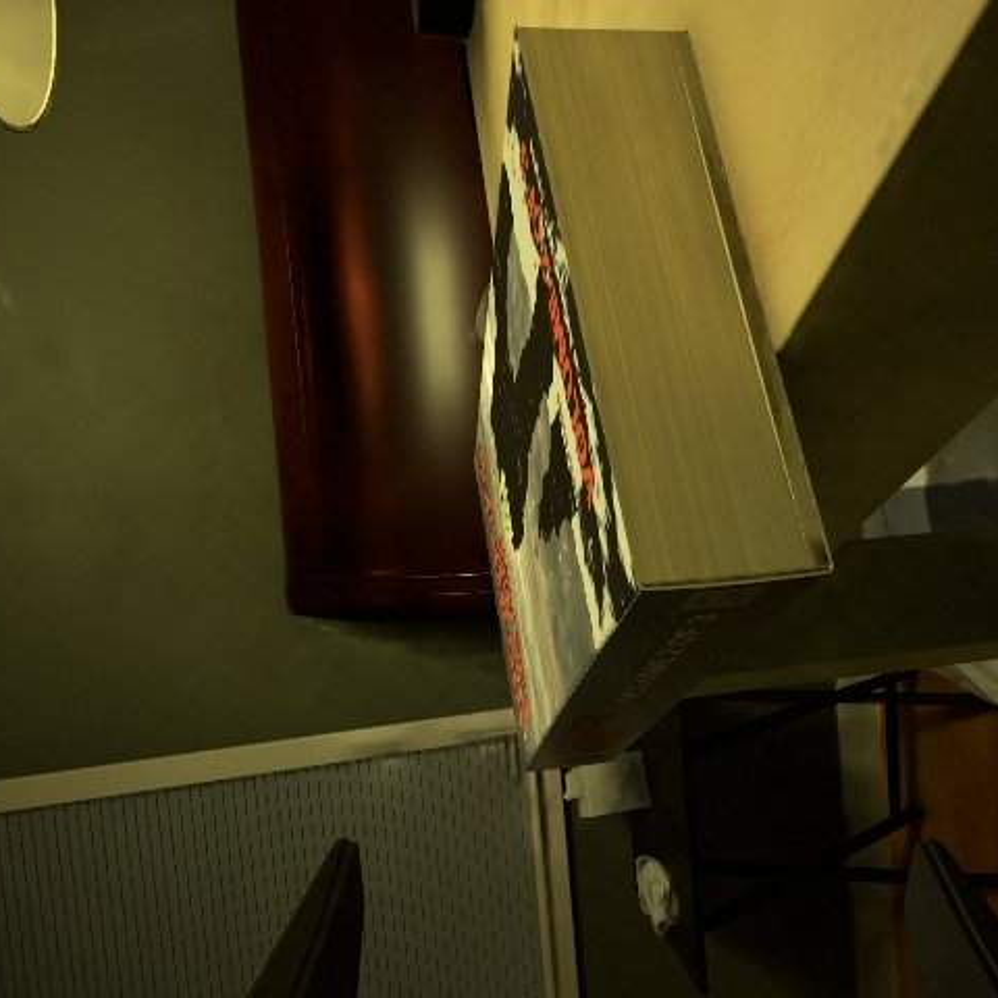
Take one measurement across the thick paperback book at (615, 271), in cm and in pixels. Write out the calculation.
Actual span ≈ 12.3 cm
Edges: (578, 29), (682, 698)
Apparent span = √((682 - 578)² + (698 - 29)²) = 677 px
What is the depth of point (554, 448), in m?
0.163
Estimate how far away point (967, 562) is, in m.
0.383
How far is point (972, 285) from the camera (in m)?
0.127
